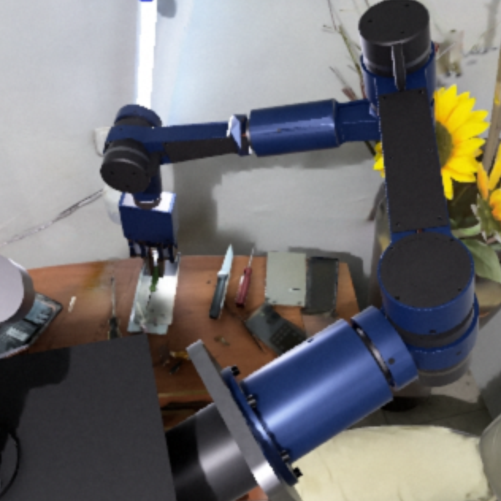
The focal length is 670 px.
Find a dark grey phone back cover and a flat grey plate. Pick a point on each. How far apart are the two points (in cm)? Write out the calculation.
Dark grey phone back cover: at (286, 332), depth ≈ 118.0 cm
Flat grey plate: at (286, 287), depth ≈ 123.1 cm
Offset across the image ≈ 8.0 cm
Depth offset = 123.1 − 118.0 = 5.1 cm
Straight-line distance = √(offset across the image² + depth offset²) = √(8.0² + 5.1²) = 9.5 cm
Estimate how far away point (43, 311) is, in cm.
113.8
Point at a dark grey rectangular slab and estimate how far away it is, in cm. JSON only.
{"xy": [316, 298], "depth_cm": 122.4}
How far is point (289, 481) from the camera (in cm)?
60.7
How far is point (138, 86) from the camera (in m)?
1.087
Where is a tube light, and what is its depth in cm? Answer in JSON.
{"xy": [148, 21], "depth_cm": 96.9}
